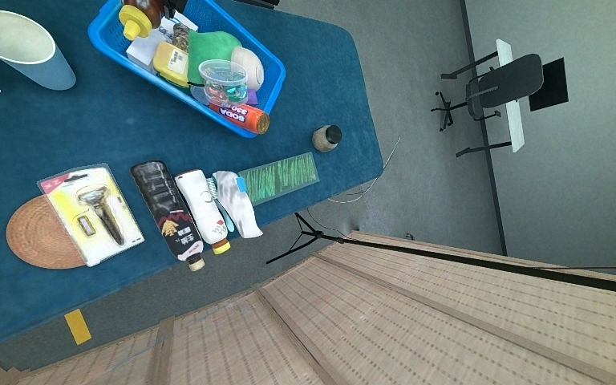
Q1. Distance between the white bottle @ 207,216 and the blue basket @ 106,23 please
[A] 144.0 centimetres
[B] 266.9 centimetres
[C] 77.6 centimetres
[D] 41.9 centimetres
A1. [D] 41.9 centimetres

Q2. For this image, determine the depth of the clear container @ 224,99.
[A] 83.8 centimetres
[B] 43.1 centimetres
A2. [B] 43.1 centimetres

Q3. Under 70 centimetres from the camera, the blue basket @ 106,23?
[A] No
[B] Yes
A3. [B] Yes

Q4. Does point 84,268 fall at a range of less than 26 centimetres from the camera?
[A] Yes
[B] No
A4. [B] No

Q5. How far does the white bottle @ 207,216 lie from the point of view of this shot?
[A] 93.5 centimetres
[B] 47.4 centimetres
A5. [B] 47.4 centimetres

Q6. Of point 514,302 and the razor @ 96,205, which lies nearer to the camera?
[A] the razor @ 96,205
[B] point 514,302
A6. [A] the razor @ 96,205

